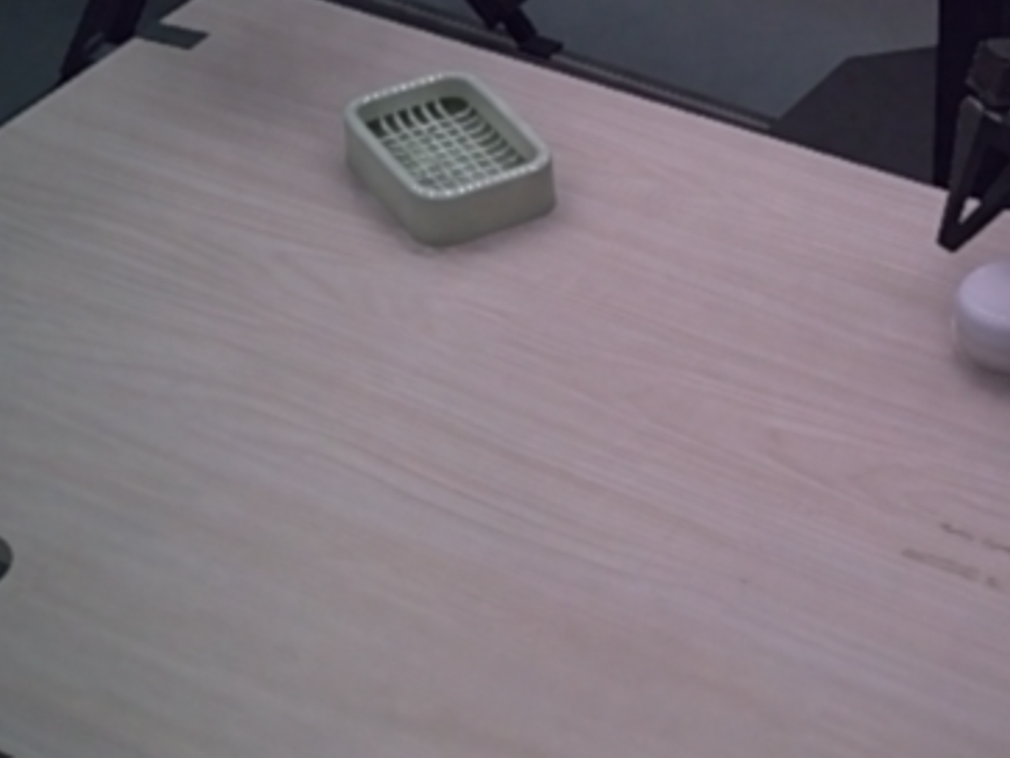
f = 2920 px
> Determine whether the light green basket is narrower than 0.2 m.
yes
